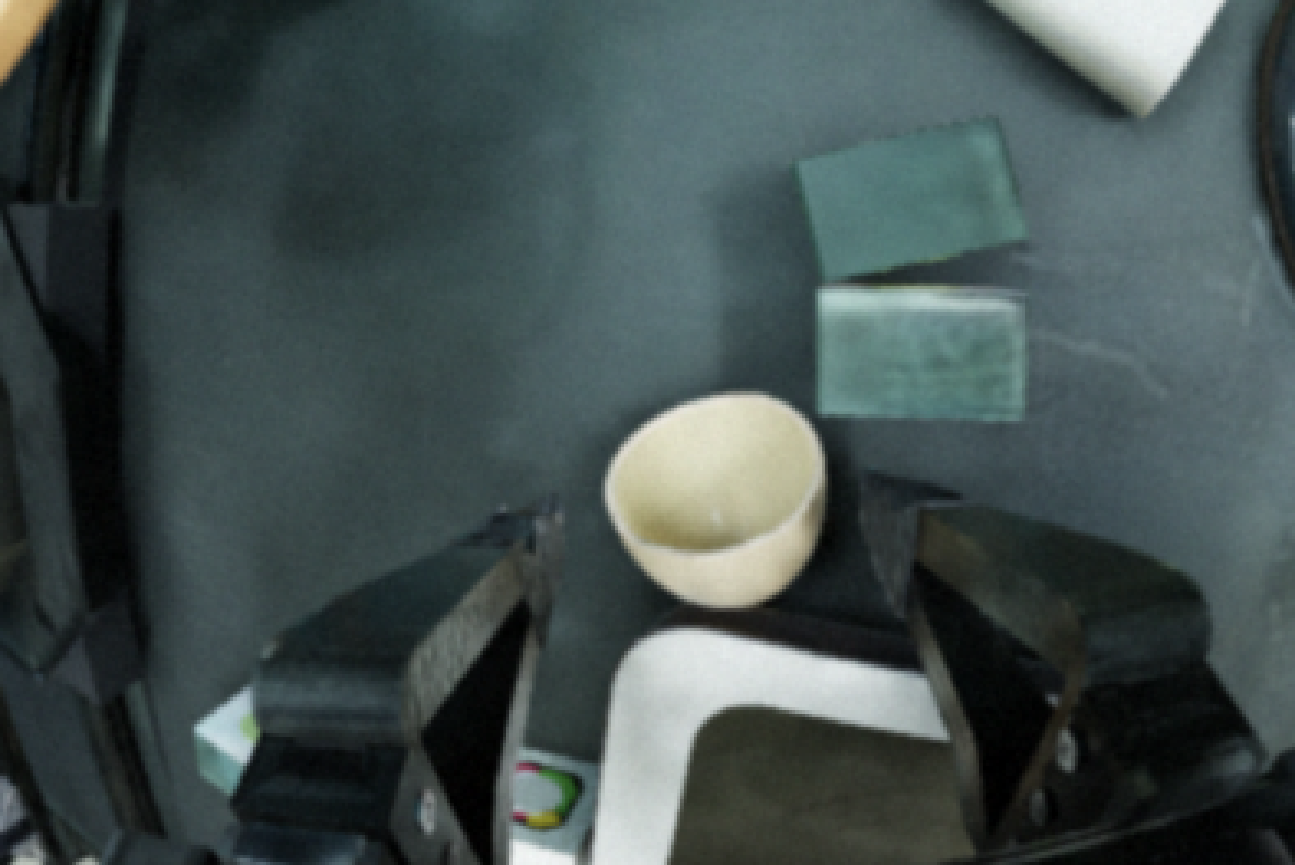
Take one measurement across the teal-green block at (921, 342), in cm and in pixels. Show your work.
Real size ≈ 2.2 cm
Opposite edges: (920, 417), (923, 286)
Size in pixels = √((923 − 920)² + (417 − 286)²) = 131 px
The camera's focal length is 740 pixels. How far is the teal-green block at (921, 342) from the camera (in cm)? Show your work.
Depth = focal length × real size ÷ size in pixels = 740 × 2.2 ÷ 131 = 12.4 cm
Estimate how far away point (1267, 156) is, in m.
0.12
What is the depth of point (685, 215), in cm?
15.9
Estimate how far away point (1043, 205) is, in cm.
14.0
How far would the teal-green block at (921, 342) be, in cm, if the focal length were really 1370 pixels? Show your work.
Depth = focal length × real size ÷ size in pixels = 1370 × 2.2 ÷ 131 = 23.0 cm
